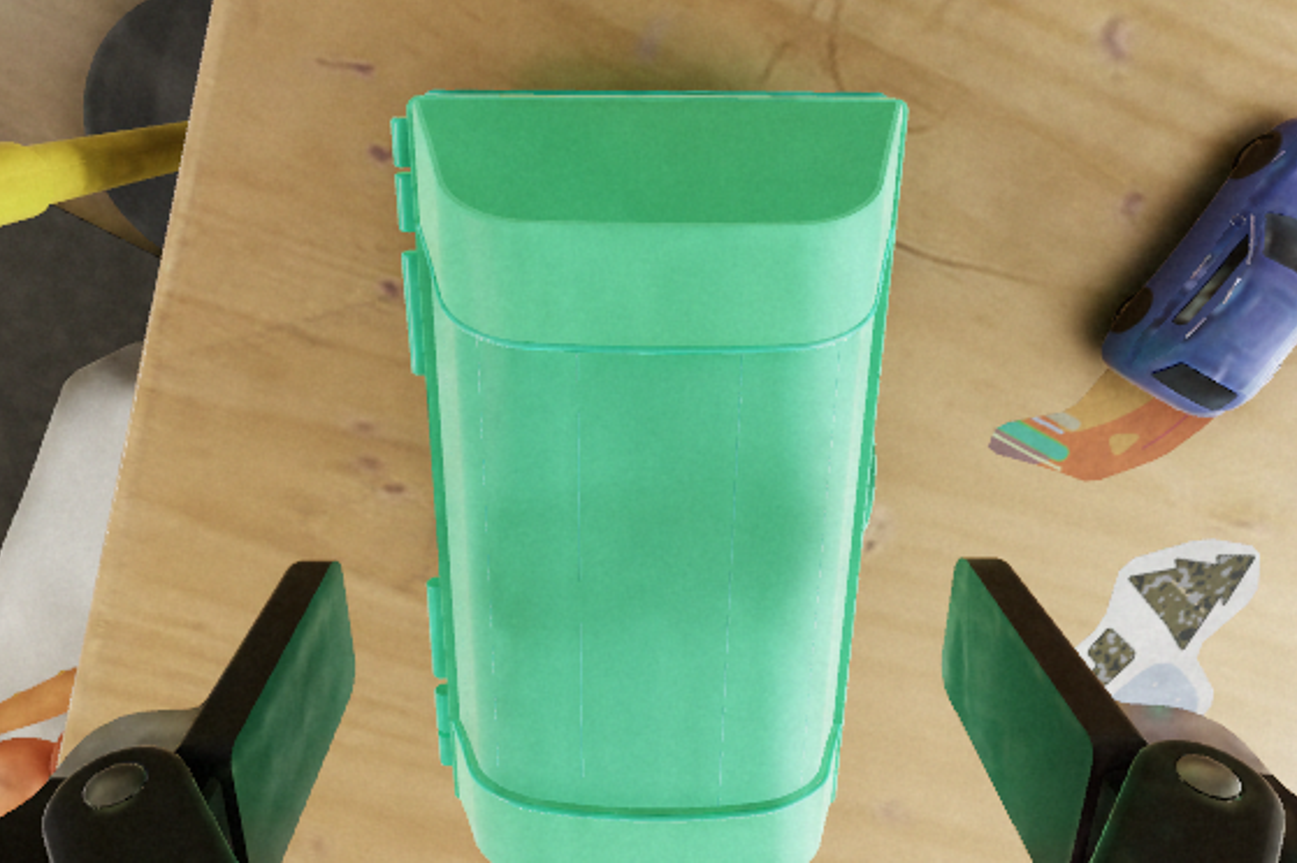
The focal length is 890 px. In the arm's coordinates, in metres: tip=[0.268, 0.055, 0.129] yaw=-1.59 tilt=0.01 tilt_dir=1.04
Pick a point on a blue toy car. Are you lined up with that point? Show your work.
Blue toy car: pixel (1198, 316)
Going straight down, the gripper lands at: (640, 379)
Gap right in the picture ≈ 0.123 m
Gap up in the picture ≈ 0.021 m
Picture right, in the arm's axes = (cos(yaw), sin(yaw)) = (cos(-1.59), sin(-1.59)) = (-0.019, -1.000)
Picture up, in the arm's axes = (-sin(yaw), cos(yaw)) = (1.000, -0.019)
Move = gap right × picture right + gap up × picture up = 0.123 × (-0.019, -1.000) + 0.021 × (1.000, -0.019) = (0.019, -0.123) m
Target = tip + move = (0.268, 0.055) + (0.019, -0.123) = (0.287, -0.068) m
Distance to move = √(0.019² + (-0.123)²) = 0.124 m
Lined up (within 0.02 m)? 0.124 ≥ 0.02, so no
